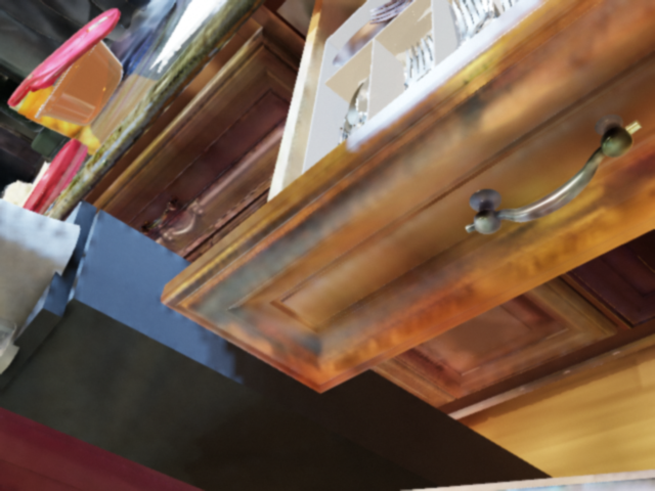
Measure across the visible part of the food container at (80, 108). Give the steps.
Real size: about 14.3 cm
Edge pixels: (63, 120), (110, 50)
Size in pixels = sqrt((110 - 63)^2 + (120 - 50)^2) = 84 px
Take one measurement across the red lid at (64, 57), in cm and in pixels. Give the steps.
Real size: about 23.4 cm
Edge pixels: (10, 106), (118, 10)
Size in pixels = sqrt((118 - 10)^2 + (106 - 10)^2) = 144 px
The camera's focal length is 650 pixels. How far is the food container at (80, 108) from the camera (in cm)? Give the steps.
Distance from the camera = focal length * real size / size in pixels = 650 * 14.3 / 84 = 110.7 cm
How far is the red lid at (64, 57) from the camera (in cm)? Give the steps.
Distance from the camera = focal length * real size / size in pixels = 650 * 23.4 / 144 = 105.6 cm
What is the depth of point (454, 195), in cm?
36.7
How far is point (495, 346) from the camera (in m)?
1.132
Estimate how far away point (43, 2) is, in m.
1.260
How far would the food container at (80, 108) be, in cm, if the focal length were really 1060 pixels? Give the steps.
Distance from the camera = focal length * real size / size in pixels = 1060 * 14.3 / 84 = 180.5 cm
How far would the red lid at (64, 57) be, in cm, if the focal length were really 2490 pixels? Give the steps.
Distance from the camera = focal length * real size / size in pixels = 2490 * 23.4 / 144 = 404.6 cm
